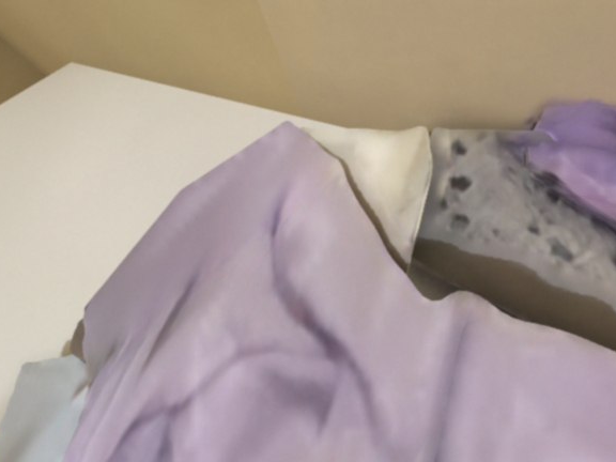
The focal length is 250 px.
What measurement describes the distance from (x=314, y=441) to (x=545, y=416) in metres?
0.057

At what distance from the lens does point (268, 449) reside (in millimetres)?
60

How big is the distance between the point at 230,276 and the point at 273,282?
0.069 feet

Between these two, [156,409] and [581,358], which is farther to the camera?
[156,409]

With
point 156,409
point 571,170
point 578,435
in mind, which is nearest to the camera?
point 578,435

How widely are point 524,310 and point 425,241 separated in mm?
51

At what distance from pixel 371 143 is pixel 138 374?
12.4 cm

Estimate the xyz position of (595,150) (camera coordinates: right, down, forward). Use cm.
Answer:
(15.4, -4.3, 11.0)

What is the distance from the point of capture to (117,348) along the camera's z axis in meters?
0.108

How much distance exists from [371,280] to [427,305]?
0.057 feet

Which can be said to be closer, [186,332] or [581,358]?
[581,358]

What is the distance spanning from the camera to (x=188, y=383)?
0.076 metres

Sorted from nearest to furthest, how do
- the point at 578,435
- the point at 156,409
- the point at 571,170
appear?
1. the point at 578,435
2. the point at 156,409
3. the point at 571,170

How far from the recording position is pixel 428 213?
0.125 metres

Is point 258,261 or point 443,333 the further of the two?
point 258,261

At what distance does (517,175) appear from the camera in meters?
0.124

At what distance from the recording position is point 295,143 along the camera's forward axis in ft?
0.457

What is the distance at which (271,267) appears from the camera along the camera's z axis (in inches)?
3.32

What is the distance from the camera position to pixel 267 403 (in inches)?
2.64

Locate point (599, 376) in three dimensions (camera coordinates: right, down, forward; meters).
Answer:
(0.071, 0.036, 0.050)

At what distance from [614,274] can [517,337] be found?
0.076 m

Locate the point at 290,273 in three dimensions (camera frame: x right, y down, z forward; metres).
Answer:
(-0.004, 0.013, 0.078)

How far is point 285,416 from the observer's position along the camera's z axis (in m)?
0.064
